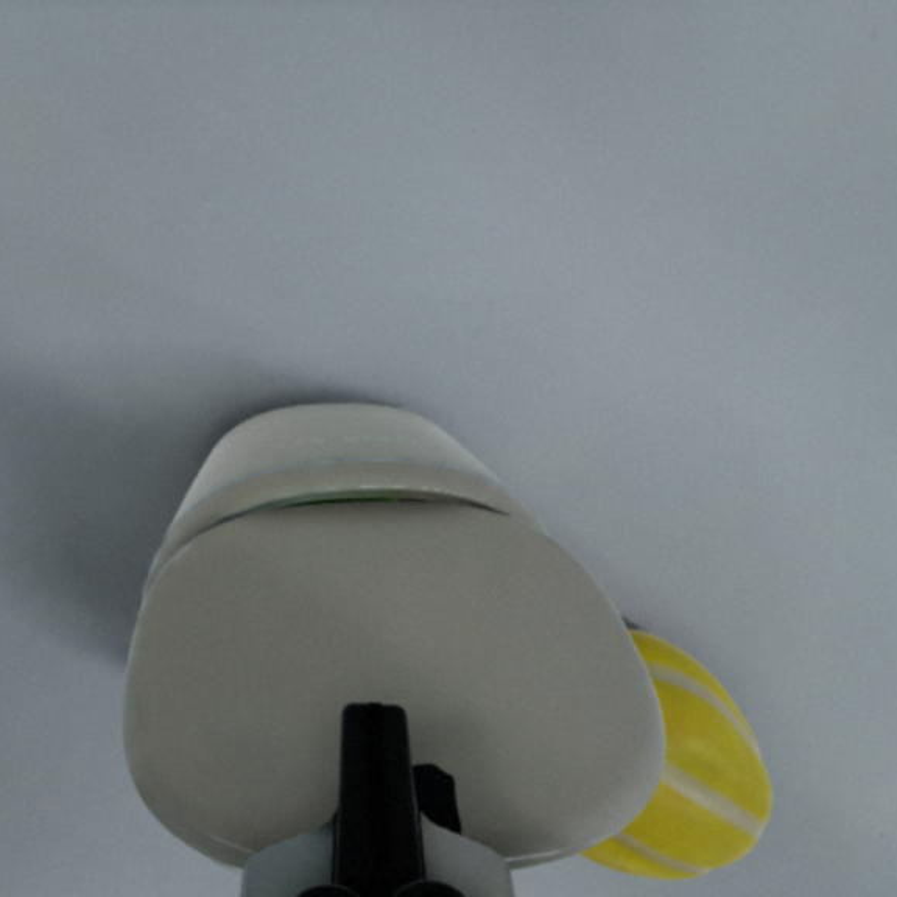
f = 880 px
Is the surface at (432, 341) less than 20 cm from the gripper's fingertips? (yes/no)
no
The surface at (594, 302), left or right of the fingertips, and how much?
9.8 cm to the right
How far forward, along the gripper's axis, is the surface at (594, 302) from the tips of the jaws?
25.2 cm
